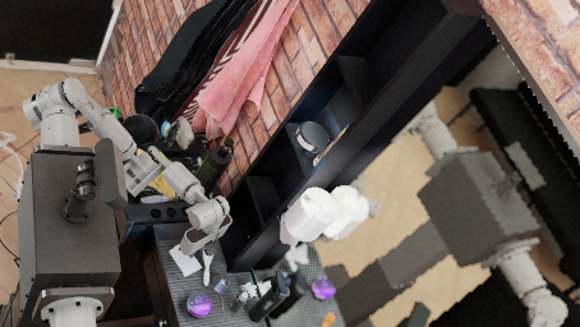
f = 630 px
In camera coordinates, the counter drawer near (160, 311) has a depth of one hundred ninety-eight centimetres.
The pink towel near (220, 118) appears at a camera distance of two hundred ten centimetres.
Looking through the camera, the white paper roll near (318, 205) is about one hundred seventy-one centimetres away.
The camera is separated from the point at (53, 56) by three hundred thirty-eight centimetres.
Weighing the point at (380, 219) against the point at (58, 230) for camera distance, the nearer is the point at (58, 230).
